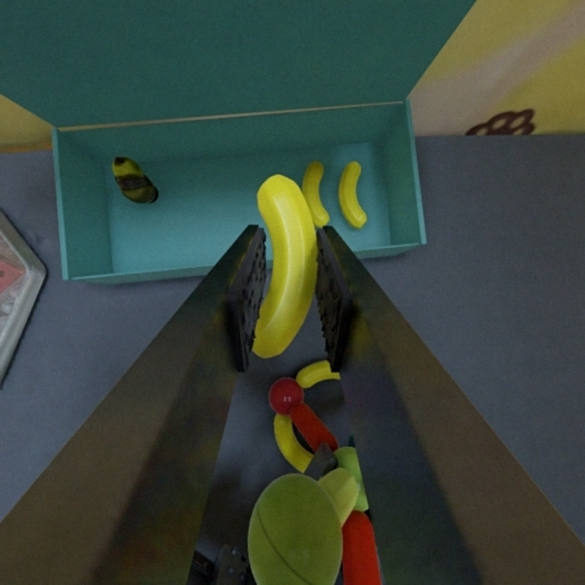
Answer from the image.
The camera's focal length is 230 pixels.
Of the green ball seen at (290, 523) and the straight stick seen at (313, 427), the camera is farther from the straight stick.
Of the small toy seen at (126, 181) and the surface at (114, 301), the camera is farther from the surface at (114, 301).
Of the yellow curved stick seen at (292, 255) and the crimson ball seen at (281, 398), the camera is farther from the crimson ball.
Of the surface at (324, 553) and the surface at (408, 165), the camera is farther from the surface at (408, 165).
Of the surface at (250, 106) and the surface at (560, 420), the camera is farther from the surface at (560, 420).
From the lens, the surface at (206, 525) is about 0.24 metres away.
